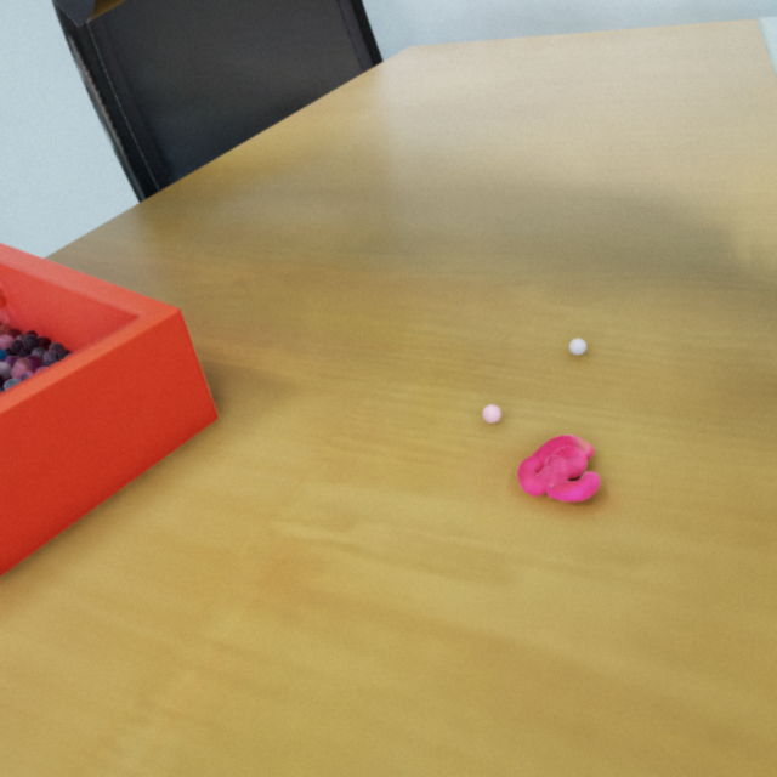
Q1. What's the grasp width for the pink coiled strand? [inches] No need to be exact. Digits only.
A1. 1

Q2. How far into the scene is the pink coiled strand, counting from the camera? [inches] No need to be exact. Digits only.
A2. 9

